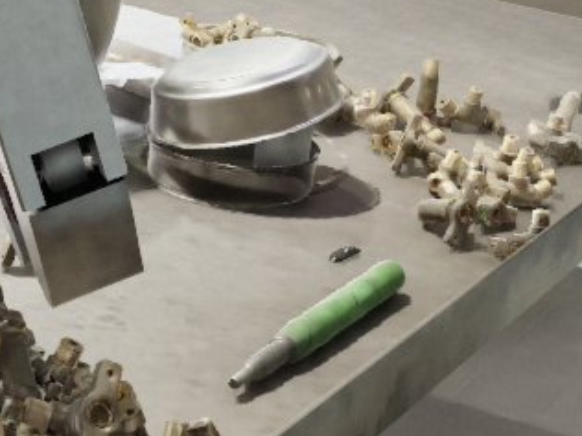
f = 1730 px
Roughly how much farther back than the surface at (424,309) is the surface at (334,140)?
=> 0.25m
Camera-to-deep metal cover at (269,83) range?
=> 0.89m
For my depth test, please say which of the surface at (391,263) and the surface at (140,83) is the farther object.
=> The surface at (140,83)
